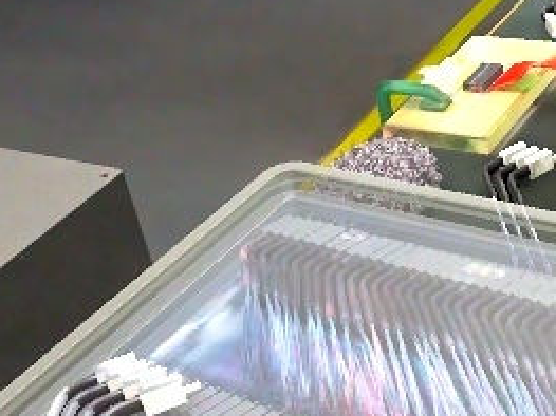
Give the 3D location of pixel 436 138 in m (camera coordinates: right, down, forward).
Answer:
(0.103, -0.045, 0.754)

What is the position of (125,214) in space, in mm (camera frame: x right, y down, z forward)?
(-201, 7, 1598)

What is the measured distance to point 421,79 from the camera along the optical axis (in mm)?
824

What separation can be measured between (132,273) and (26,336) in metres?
0.187

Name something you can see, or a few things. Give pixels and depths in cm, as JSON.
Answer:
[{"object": "wire harness", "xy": [100, 389], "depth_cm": 52.9}]

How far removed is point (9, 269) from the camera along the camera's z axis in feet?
4.765

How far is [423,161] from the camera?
2.272 feet

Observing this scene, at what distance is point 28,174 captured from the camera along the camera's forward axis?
1.633 m

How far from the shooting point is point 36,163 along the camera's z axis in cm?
165.5

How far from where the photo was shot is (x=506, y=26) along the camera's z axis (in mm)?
891

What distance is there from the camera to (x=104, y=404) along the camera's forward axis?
1.715ft

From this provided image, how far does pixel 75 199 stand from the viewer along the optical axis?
1.544 metres
